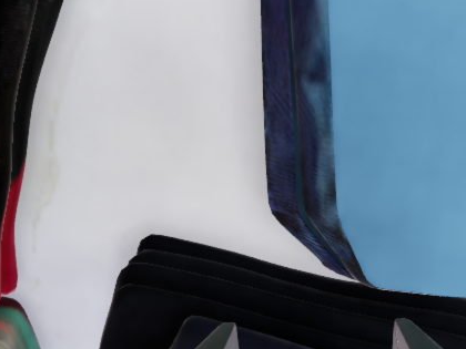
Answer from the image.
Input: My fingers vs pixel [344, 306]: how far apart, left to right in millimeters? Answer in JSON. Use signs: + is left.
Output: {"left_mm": -12}
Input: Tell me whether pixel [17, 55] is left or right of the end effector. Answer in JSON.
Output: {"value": "left"}
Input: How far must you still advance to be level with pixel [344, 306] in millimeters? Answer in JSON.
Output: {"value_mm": 66}
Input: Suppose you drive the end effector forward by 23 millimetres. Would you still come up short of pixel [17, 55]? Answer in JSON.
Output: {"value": true}
